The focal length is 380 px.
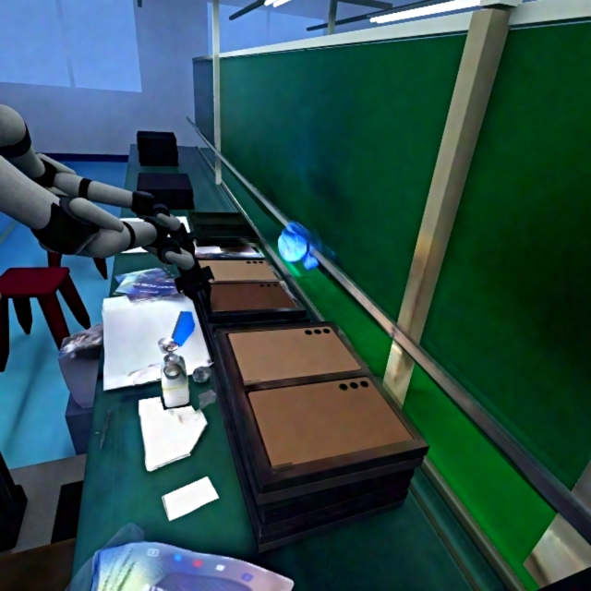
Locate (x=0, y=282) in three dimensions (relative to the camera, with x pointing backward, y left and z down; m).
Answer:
(-1.916, 1.481, -0.067)

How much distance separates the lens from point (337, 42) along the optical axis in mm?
976

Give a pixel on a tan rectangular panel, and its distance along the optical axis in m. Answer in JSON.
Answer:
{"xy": [369, 417], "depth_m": 0.694}

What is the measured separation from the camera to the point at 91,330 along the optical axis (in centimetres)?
139.3

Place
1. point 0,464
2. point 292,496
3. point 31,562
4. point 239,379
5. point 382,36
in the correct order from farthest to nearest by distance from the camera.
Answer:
1. point 0,464
2. point 31,562
3. point 382,36
4. point 239,379
5. point 292,496

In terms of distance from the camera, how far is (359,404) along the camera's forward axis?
72.0cm

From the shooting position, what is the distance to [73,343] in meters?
1.354

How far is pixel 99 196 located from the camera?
112.7 cm

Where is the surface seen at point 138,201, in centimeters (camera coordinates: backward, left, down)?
(-114.7, 47.0, -28.2)

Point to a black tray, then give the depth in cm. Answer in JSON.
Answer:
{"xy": [202, 297], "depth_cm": 111.8}

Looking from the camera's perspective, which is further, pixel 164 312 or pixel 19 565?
pixel 164 312

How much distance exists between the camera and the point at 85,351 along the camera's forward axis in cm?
133.3

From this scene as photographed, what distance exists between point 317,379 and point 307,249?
1.592 ft

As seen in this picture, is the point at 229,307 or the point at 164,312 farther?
the point at 164,312

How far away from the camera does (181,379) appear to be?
891mm

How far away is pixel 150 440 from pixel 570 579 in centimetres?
74.2

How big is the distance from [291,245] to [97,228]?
0.639 m

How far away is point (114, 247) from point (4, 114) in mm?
412

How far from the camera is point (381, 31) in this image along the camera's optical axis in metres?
0.794
